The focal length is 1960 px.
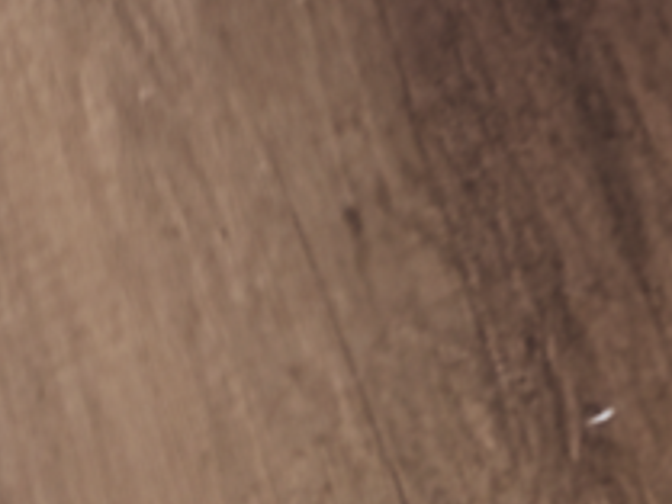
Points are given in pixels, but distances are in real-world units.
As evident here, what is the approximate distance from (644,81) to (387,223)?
6.7 cm

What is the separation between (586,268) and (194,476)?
0.377ft

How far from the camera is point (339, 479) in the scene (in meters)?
0.393

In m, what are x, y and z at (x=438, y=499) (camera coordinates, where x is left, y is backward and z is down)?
(-0.020, -0.373, 0.047)

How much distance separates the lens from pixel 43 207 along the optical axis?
1.549 feet

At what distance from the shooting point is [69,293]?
1.516ft

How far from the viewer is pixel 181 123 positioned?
43.7 cm

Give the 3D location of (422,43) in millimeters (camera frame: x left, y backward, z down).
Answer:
(-17, -385, -41)

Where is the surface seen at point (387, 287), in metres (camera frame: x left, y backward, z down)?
(-0.010, -0.387, 0.007)

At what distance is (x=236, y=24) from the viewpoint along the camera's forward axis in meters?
0.426

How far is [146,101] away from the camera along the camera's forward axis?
0.447 metres

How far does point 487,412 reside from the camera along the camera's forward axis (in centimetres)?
36.5

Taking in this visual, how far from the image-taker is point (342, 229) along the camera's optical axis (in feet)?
1.304

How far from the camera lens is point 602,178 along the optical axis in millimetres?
350
